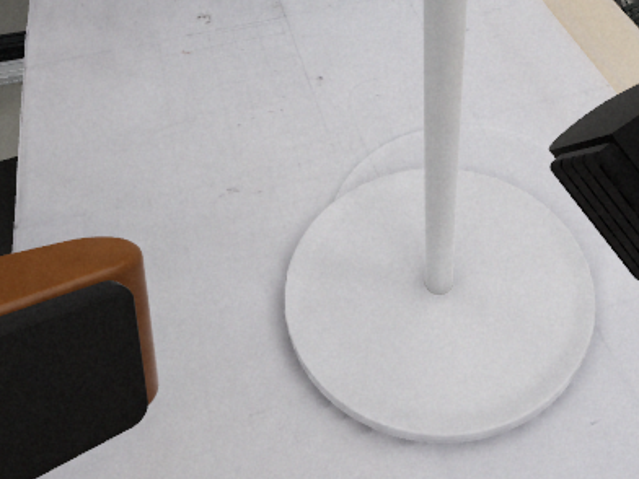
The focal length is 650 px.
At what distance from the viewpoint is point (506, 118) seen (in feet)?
1.749

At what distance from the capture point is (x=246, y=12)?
2.159ft

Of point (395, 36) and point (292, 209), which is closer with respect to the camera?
point (292, 209)

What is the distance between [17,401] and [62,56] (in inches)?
24.52

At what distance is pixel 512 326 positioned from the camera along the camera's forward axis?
40.8 cm

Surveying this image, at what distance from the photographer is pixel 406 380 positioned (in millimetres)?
397

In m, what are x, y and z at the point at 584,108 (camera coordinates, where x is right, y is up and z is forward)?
(0.228, 0.113, 0.530)

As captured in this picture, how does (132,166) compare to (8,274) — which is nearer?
(8,274)

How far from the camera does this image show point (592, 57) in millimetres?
597

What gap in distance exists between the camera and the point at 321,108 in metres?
0.563

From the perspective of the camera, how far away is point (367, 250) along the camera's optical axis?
1.499 feet

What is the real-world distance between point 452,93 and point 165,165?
0.311 meters

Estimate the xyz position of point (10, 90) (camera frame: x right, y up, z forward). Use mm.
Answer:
(-715, 355, 1624)

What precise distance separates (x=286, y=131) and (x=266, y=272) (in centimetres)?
14.1

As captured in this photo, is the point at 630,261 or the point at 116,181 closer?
the point at 630,261

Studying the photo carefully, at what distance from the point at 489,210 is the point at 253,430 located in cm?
21.9

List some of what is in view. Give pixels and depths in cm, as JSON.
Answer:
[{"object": "white hanging stand", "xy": [465, 279], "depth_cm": 43.3}]

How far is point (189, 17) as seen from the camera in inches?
26.04
